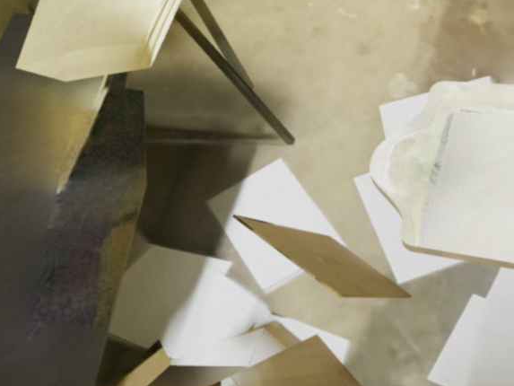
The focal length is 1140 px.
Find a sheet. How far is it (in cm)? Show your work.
Pixel: (220, 333)
Opposite edges: (205, 366), (250, 296)
Size in the image = √((250 - 205)² + (366 - 296)²) = 83 px
True size ≈ 21.8 cm
Distance from the camera = focal length · true size / size in the image = 1140 · 21.8 / 83 = 299.4 cm
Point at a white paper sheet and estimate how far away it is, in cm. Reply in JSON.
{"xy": [474, 360], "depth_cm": 272.8}
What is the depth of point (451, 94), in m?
2.118
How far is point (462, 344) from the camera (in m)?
2.764
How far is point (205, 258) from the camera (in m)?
3.122
